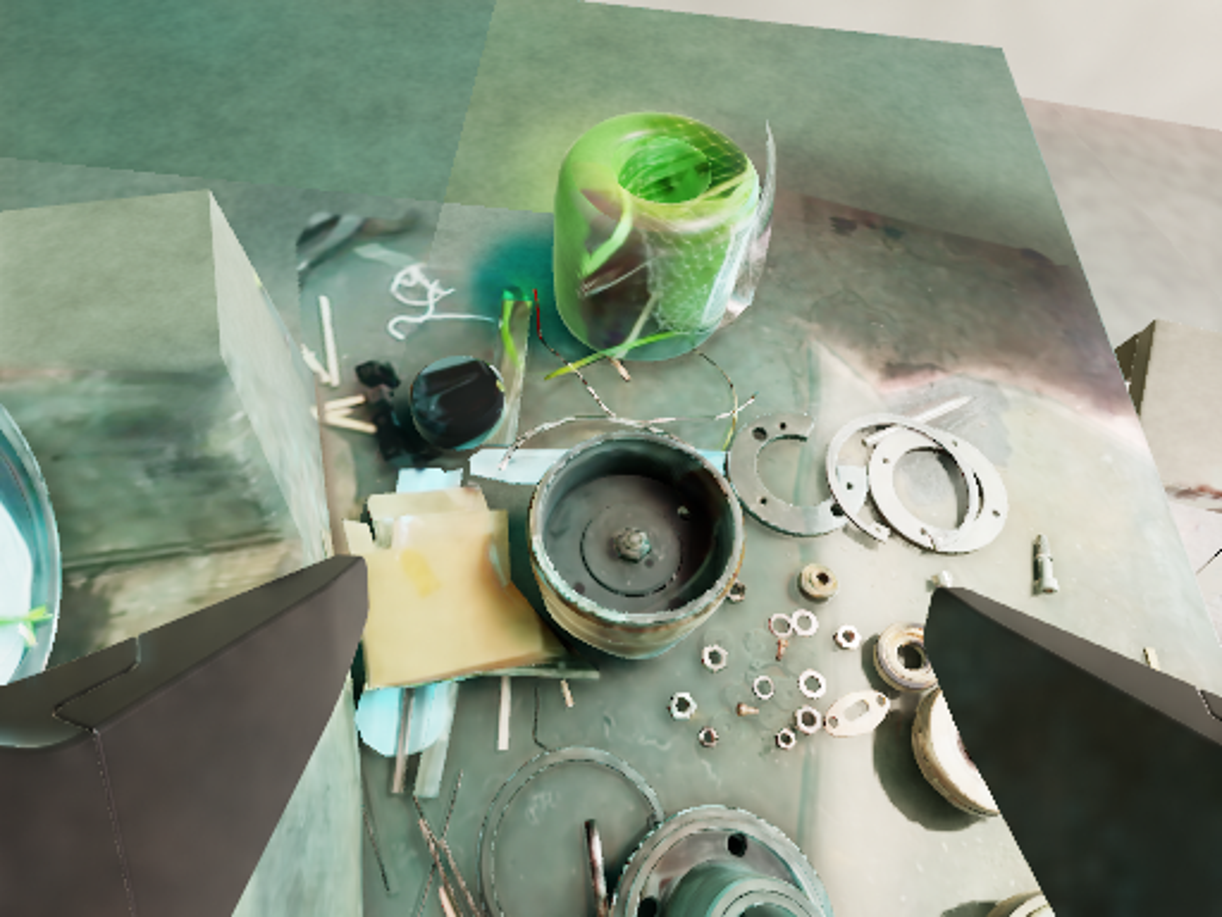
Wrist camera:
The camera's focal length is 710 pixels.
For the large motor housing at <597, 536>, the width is 10.3cm.
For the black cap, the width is 5.3cm.
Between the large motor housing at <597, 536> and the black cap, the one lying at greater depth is the black cap.
